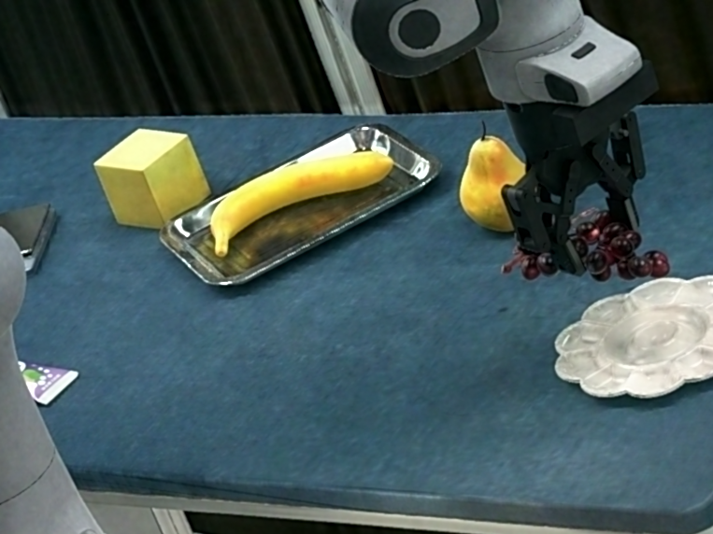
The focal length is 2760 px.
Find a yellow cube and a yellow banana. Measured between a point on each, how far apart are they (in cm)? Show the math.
Yellow cube: pixel (160, 192), depth ≈ 270.4 cm
Yellow banana: pixel (306, 177), depth ≈ 266.4 cm
Difference in the image plane ≈ 14.7 cm
Depth difference = 270.4 - 266.4 = 4.0 cm
Total distance = sqrt(difference in the image plane^2 + depth difference^2) = sqrt(14.7^2 + 4.0^2) = 15.2 cm
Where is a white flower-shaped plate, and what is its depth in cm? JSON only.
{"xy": [600, 350], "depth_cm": 228.7}
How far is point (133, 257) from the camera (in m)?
2.690
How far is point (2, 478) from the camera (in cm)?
206.4
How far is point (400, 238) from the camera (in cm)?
257.2
